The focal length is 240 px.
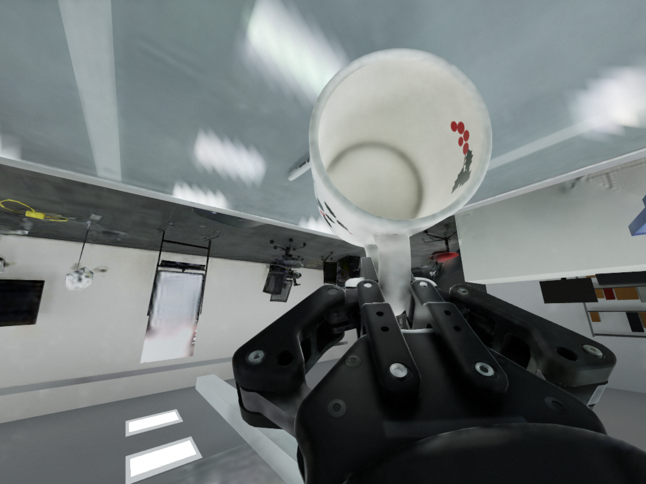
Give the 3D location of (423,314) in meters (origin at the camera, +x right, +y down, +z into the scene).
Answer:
(0.045, 0.032, 0.102)

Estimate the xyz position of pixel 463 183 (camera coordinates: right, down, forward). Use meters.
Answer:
(0.075, -0.031, 0.119)

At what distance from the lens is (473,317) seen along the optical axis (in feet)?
0.385

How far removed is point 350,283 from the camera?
13.5cm

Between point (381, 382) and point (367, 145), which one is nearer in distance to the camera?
point (381, 382)

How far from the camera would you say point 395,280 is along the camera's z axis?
4.66 inches

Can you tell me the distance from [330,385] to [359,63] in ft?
0.444

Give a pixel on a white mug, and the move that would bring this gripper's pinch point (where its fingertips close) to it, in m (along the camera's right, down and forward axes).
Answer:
(390, 124), offset (0.010, -0.108, 0.009)

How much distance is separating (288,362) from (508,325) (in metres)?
0.090

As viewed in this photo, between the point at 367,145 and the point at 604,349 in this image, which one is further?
the point at 367,145

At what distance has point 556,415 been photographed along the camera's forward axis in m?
0.058

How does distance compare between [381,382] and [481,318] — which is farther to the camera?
[481,318]

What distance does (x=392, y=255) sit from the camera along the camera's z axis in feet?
0.390

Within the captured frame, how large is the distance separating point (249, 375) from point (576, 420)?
3.59 inches

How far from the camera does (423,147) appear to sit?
17.5 cm

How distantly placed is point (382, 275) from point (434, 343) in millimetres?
42

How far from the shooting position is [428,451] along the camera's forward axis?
0.115 feet

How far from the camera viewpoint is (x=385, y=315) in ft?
0.298
